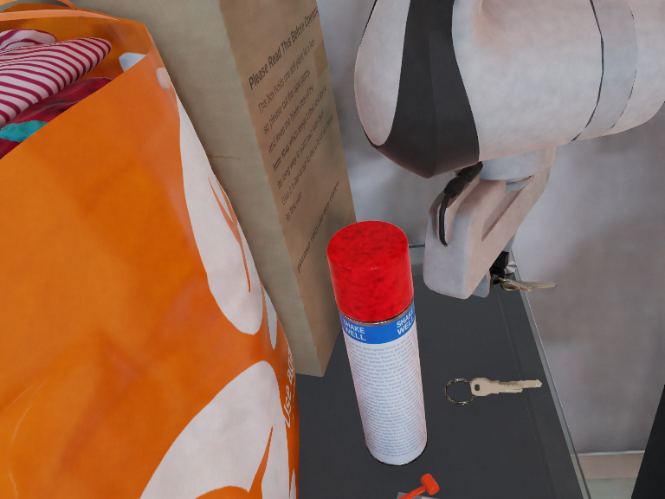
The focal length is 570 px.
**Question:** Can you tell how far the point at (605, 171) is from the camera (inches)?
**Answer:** 24.7 inches.

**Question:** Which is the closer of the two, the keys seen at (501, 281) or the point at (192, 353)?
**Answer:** The point at (192, 353).

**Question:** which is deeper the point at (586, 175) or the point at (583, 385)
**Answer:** The point at (583, 385).

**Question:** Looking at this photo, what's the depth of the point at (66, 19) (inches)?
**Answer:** 14.0 inches.

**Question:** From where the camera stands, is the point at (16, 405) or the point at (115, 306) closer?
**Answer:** The point at (16, 405).

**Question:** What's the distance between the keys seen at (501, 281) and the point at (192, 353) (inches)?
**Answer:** 12.3 inches.

